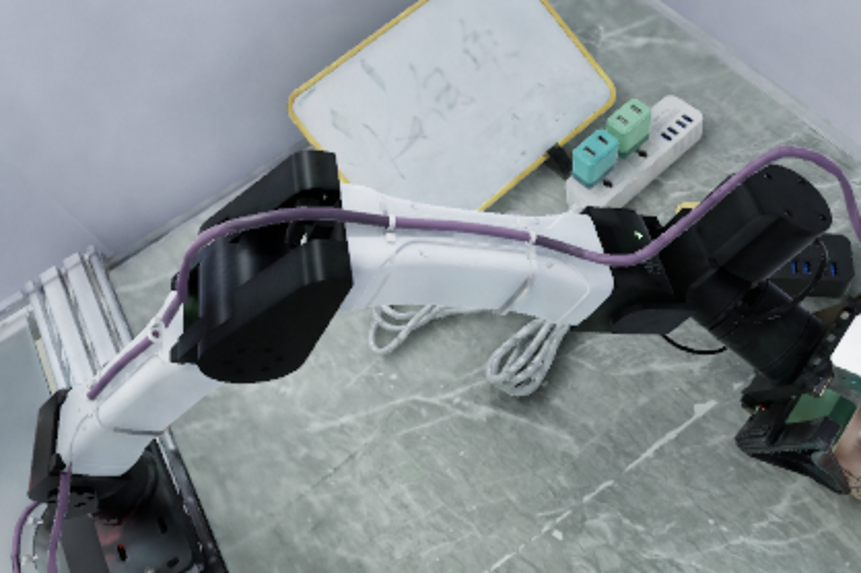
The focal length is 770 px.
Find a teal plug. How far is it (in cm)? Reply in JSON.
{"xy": [602, 157], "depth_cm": 72.9}
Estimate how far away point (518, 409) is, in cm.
69.3
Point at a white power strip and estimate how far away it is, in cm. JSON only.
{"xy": [676, 128], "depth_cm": 78.3}
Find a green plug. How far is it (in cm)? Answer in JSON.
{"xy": [637, 118], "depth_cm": 74.3}
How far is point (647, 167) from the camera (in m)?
0.766
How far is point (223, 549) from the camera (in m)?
0.681
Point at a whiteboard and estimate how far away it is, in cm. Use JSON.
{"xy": [433, 141], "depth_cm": 78.8}
